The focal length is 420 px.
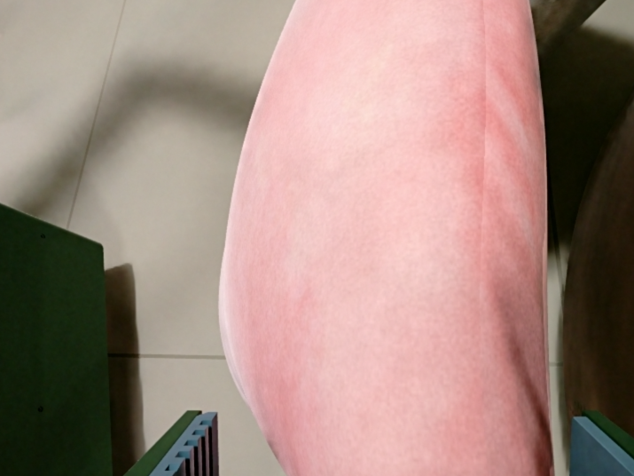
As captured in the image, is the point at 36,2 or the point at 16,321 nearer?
the point at 16,321

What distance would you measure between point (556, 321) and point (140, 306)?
1.502 feet

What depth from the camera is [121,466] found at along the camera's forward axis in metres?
0.468

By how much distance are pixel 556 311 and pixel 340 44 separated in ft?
1.202

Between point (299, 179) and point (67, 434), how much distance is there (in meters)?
0.377

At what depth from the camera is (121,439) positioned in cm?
47.8

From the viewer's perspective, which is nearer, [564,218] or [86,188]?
[564,218]

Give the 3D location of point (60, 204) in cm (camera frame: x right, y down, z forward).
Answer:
(-34.1, -4.4, 61.2)

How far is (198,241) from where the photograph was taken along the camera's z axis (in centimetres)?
53.1

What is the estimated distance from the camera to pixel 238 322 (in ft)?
0.491

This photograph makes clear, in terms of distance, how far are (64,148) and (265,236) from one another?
628 mm

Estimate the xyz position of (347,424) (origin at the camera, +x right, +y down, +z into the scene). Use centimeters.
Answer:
(0.6, 3.7, 8.3)

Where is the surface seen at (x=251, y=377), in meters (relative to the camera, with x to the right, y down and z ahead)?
(-0.020, 0.043, 0.134)

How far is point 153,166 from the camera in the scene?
0.589 meters

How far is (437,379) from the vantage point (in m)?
0.079

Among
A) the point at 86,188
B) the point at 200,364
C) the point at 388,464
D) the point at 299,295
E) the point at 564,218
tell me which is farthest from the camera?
the point at 86,188

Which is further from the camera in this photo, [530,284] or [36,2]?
[36,2]

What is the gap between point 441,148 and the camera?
9.8 cm

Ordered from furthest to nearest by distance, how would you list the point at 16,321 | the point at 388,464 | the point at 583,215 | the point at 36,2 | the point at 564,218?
the point at 36,2, the point at 564,218, the point at 16,321, the point at 583,215, the point at 388,464

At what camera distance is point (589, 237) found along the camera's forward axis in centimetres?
27.8

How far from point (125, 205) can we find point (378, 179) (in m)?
0.546

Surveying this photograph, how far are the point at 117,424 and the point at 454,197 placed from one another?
509mm

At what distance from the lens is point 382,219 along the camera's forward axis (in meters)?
0.096
